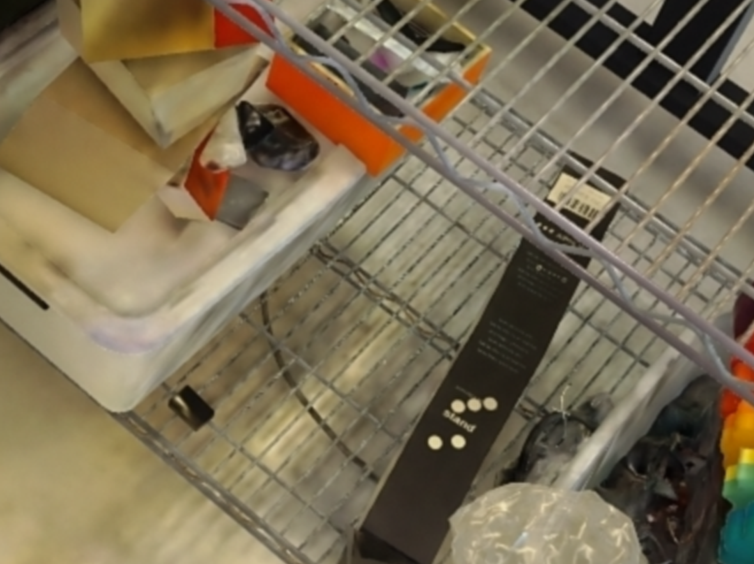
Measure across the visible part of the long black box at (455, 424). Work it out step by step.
Real size: about 6.4 cm
Endpoints: (425, 406), (491, 447)
Size in the image = sqrt((491 - 425)^2 + (447 - 406)^2) = 78 px
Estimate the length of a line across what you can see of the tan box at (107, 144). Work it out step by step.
Real size: about 21.8 cm
Endpoints: (0, 145), (260, 143)
Size in the image = sqrt((260 - 0)^2 + (145 - 143)^2) = 260 px
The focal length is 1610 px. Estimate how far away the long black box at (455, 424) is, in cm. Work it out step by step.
Depth = focal length * real size / size in the image = 1610 * 6.4 / 78 = 132.1 cm
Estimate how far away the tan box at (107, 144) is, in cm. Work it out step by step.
Depth = focal length * real size / size in the image = 1610 * 21.8 / 260 = 135.0 cm
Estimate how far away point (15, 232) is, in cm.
130.5
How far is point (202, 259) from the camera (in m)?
1.329
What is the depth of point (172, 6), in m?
1.153
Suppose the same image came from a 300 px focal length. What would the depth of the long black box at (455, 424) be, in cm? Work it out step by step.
Depth = focal length * real size / size in the image = 300 * 6.4 / 78 = 24.6 cm
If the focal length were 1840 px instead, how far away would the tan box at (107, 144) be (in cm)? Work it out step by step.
Depth = focal length * real size / size in the image = 1840 * 21.8 / 260 = 154.3 cm
